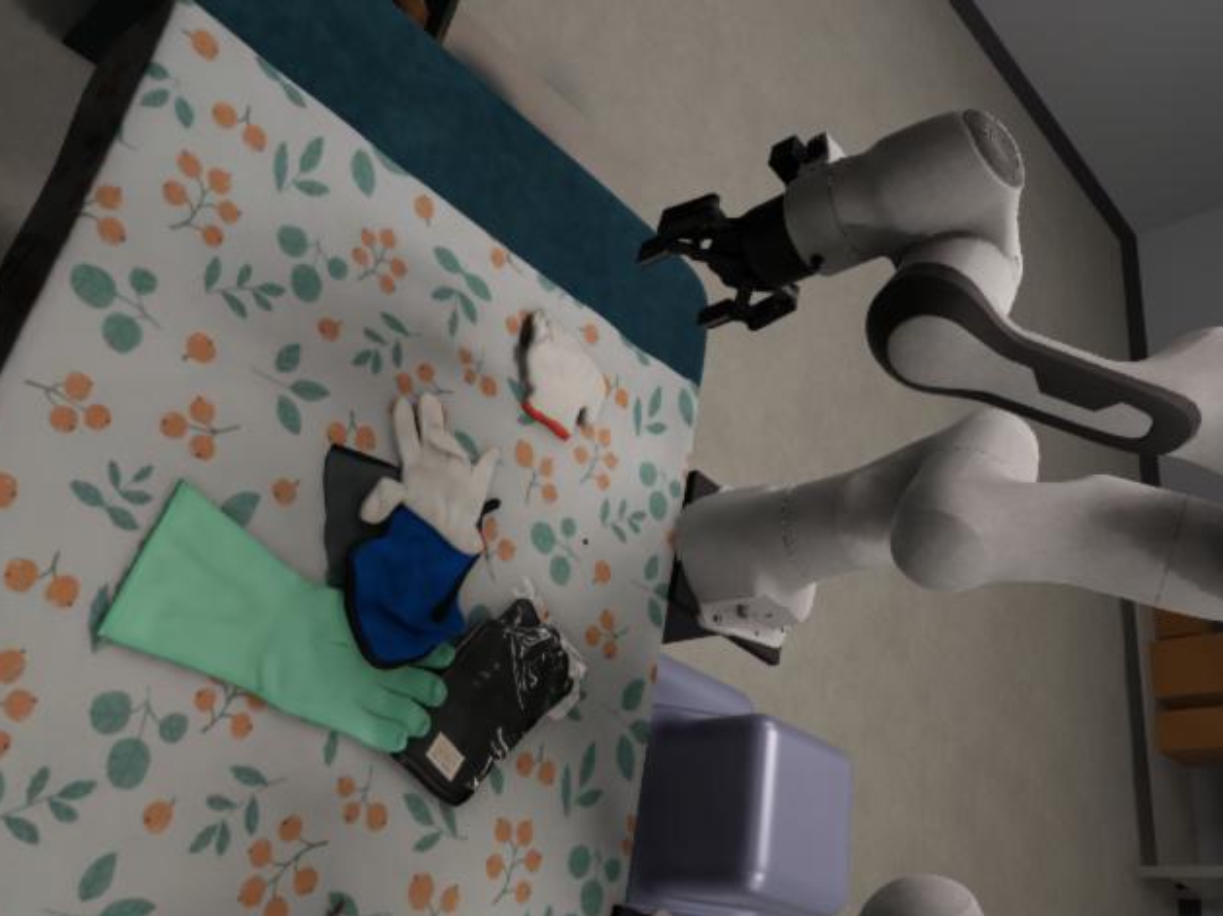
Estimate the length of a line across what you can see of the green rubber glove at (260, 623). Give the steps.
Real size ≈ 27.4 cm
Edges: (136, 554), (429, 717)
Apparent size = √((429 − 136)² + (717 − 554)²) = 335 px
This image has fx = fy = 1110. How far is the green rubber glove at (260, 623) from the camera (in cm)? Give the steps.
Distance from the camera = focal length × real size ÷ apparent size = 1110 × 27.4 ÷ 335 = 90.8 cm
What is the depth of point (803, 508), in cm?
119.3
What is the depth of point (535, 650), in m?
1.07
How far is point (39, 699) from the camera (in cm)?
74.6
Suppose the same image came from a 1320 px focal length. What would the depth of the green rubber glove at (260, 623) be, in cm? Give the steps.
Distance from the camera = focal length × real size ÷ apparent size = 1320 × 27.4 ÷ 335 = 108.0 cm
